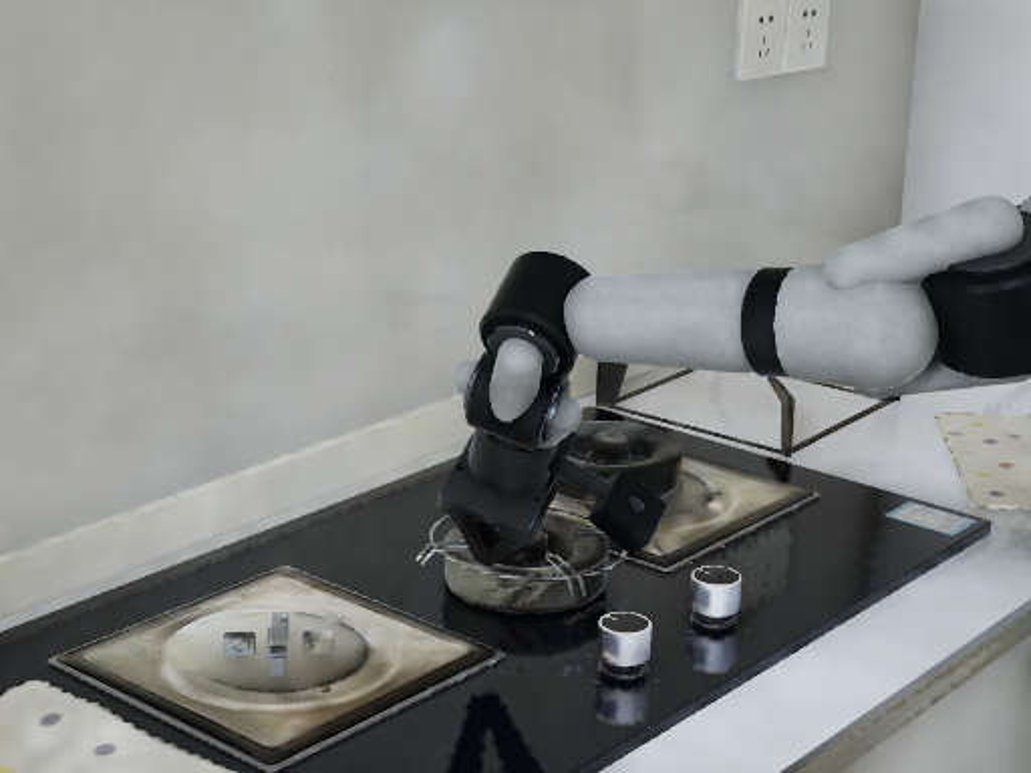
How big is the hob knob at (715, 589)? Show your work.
Real size ≈ 4.5 cm
Endpoints: (715, 566), (715, 626)
Size in the image = 626 - 566 = 60 px
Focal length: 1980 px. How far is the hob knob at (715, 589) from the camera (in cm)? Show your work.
Depth = focal length * real size / size in the image = 1980 * 4.5 / 60 = 148.5 cm
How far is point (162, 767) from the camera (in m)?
1.23
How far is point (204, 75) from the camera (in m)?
1.51
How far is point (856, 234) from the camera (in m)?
2.36
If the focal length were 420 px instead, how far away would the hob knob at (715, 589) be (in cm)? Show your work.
Depth = focal length * real size / size in the image = 420 * 4.5 / 60 = 31.5 cm
